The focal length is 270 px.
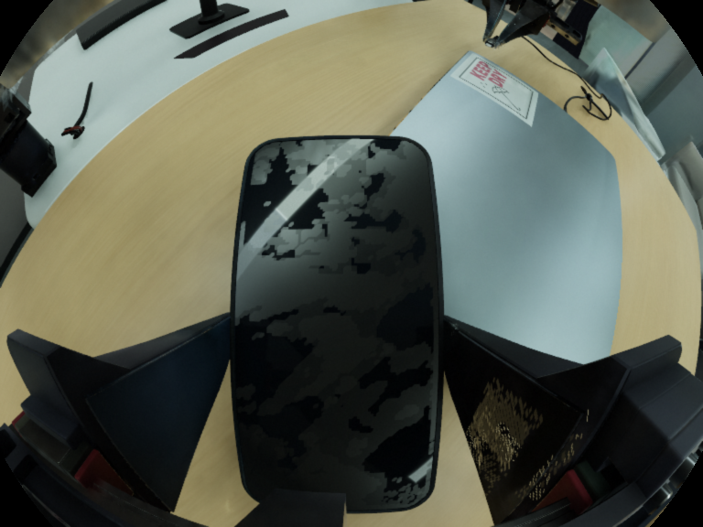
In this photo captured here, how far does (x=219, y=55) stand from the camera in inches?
9.08

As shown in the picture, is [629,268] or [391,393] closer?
[391,393]

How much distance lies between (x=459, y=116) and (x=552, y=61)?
411 mm

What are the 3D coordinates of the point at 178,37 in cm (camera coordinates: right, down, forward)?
(-25.0, -32.8, 24.3)

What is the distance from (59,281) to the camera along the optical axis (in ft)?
0.435

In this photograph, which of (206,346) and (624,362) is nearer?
(624,362)

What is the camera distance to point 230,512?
0.343 feet

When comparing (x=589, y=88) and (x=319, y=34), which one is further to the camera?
(x=589, y=88)

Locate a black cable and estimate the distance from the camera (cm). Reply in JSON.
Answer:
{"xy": [589, 96], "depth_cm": 27.3}

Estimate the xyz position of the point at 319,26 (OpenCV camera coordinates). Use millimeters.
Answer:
(-41, -301, 254)

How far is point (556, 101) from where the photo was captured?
26.2 cm

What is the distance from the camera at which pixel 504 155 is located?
0.175 metres

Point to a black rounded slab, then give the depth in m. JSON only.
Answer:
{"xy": [341, 235], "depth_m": 0.102}

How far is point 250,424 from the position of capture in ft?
0.290

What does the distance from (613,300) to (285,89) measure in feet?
1.083

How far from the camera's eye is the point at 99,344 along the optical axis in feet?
0.413

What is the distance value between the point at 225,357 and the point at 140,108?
29.2 centimetres

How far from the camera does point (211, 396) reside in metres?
0.076

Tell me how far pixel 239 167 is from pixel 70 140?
0.270 m
